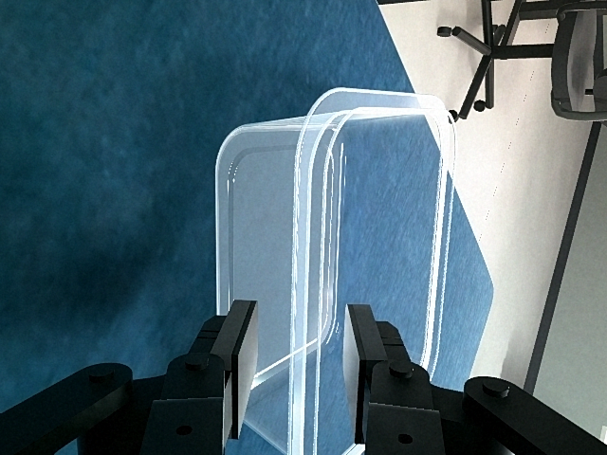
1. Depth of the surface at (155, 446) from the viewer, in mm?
Approximately 79 mm.
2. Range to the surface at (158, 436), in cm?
Close to 8.1 cm.
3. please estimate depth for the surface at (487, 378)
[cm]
Depth: 10.8 cm.
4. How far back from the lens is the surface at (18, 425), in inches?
It's 3.6 in away.
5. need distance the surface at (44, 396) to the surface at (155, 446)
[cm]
They're about 3.4 cm apart.
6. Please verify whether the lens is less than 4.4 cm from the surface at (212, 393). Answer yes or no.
No
